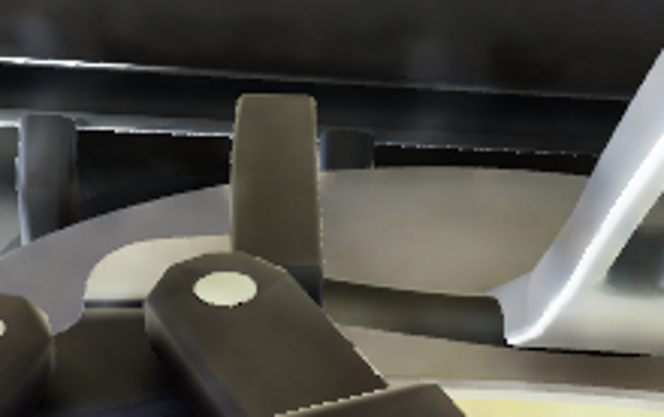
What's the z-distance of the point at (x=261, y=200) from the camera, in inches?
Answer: 5.6 in.
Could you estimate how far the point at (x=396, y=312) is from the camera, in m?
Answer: 0.203 m.
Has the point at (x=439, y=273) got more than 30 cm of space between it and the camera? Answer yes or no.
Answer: No.
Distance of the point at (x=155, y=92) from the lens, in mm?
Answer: 270 mm.
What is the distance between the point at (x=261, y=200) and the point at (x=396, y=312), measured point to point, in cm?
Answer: 6.4 cm.
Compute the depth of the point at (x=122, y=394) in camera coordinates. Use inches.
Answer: 4.7 in.
